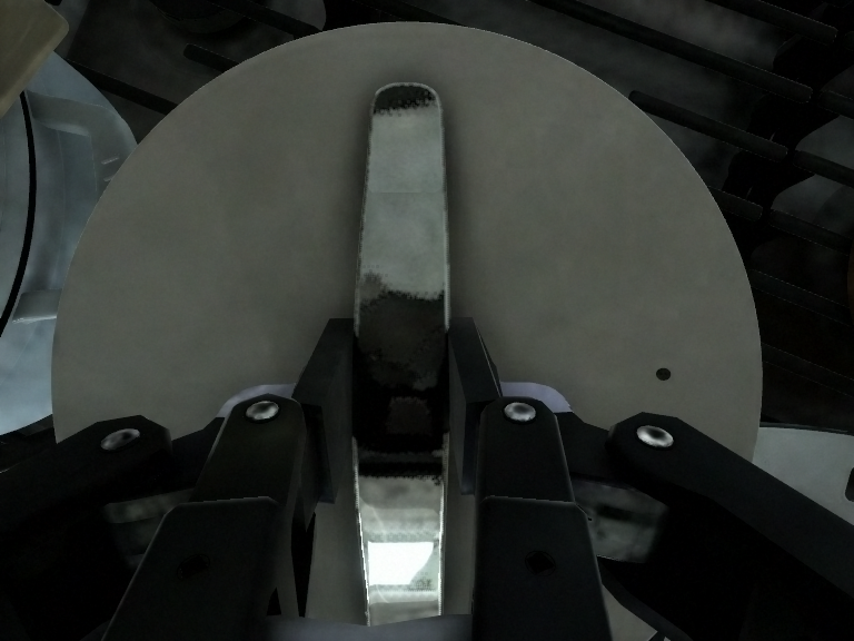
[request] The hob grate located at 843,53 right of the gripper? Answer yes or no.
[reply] yes
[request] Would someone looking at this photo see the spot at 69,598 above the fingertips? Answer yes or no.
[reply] No.
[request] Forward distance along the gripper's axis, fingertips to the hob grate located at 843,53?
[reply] 200 mm in the pointing direction.
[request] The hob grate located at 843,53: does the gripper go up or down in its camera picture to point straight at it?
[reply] The gripper should go up.
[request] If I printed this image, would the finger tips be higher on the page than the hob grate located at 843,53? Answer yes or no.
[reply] No.
